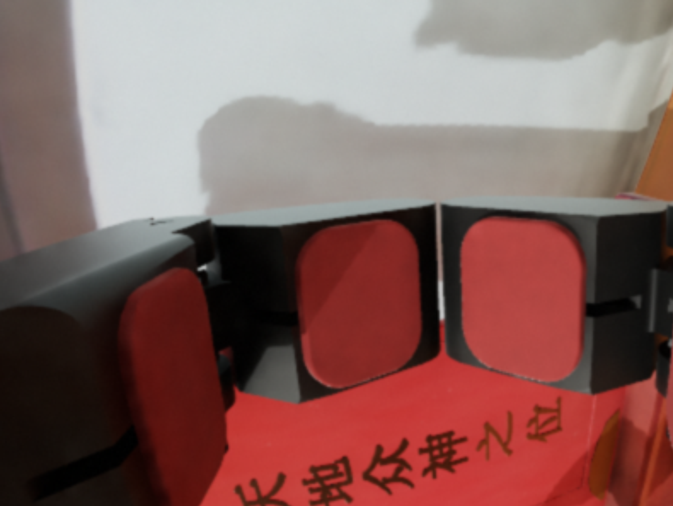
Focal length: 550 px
How far from the camera would you say pixel (590, 491) is?
[A] 24 centimetres [B] 12 centimetres [C] 6 centimetres [D] 3 centimetres

A

How far from the camera would you say pixel (435, 431) is?
[A] 9 centimetres [B] 20 centimetres

B

How far from the camera would you say pixel (247, 382) is?
[A] 22 centimetres [B] 7 centimetres [C] 40 centimetres [D] 12 centimetres

D

How far from the camera would you say pixel (433, 239) is?
[A] 8 centimetres [B] 21 centimetres [C] 13 centimetres [D] 33 centimetres

C

How far from the camera would you say pixel (356, 324) is?
[A] 8 centimetres [B] 17 centimetres [C] 12 centimetres [D] 5 centimetres

C

How far from the camera would you say pixel (520, 222) is?
[A] 11 centimetres [B] 7 centimetres [C] 5 centimetres

A

